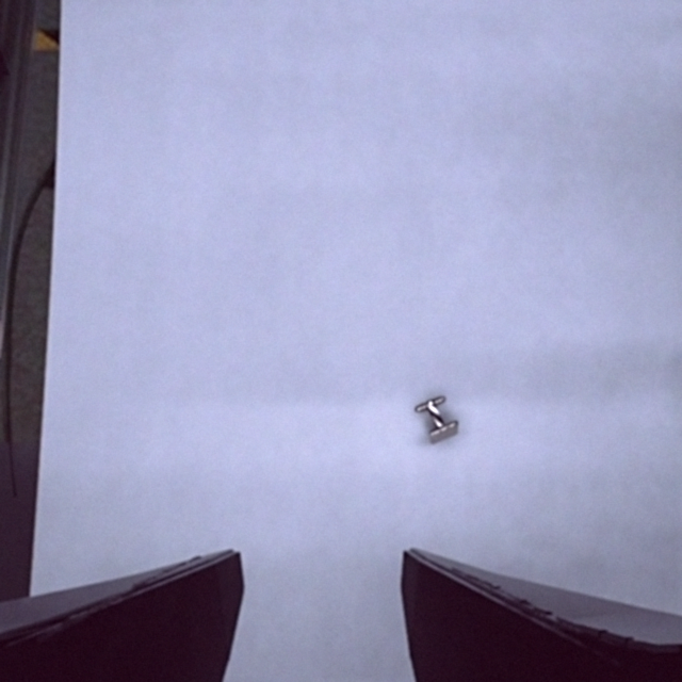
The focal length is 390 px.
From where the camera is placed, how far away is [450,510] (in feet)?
0.668

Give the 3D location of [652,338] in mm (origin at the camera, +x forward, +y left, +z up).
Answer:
(210, -167, 1)

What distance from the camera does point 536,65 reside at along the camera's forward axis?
225mm

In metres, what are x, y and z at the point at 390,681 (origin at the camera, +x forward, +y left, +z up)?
(0.197, -0.025, -0.170)

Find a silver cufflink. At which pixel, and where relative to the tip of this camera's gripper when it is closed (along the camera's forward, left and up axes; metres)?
(443, 433), offset (0.112, -0.056, -0.003)

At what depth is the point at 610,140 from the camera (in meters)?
0.220

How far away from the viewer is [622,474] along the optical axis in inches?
8.04

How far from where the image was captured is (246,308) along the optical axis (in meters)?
0.214

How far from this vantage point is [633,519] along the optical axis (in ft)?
0.663

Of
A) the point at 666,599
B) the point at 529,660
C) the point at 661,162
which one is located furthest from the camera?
the point at 661,162

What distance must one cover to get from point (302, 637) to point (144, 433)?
13.3 cm

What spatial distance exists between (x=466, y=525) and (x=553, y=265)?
0.146 metres

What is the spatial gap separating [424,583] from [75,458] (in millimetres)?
212

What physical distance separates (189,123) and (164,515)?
0.216 meters

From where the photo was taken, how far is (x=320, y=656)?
198 mm

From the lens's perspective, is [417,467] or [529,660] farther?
[417,467]

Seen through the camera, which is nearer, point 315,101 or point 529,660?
point 529,660

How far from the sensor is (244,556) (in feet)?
0.666
